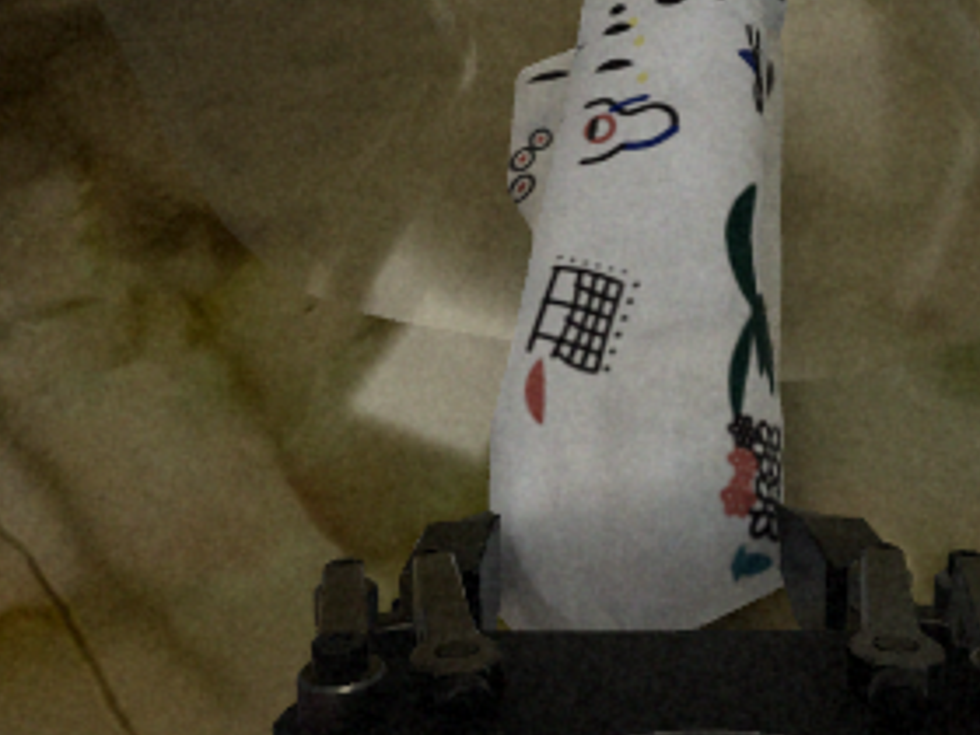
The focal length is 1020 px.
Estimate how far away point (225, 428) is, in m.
0.312
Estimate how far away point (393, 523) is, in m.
0.289
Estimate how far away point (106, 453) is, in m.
0.309
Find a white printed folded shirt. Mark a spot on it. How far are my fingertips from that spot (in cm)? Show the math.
Where the fingertips would meet: pixel (638, 516), depth: about 23.2 cm
White printed folded shirt: pixel (673, 211), depth: about 24.9 cm
Forward = object depth - fingertip depth = 24.9 - 23.2 = 1.7 cm
Right of the fingertips: about 0.9 cm
Down from the fingertips: about -7.2 cm
Straight-line distance = sqrt(forward^2 + right^2 + down^2) = sqrt(1.7^2 + 0.9^2 + (-7.2)^2) = 7.5 cm
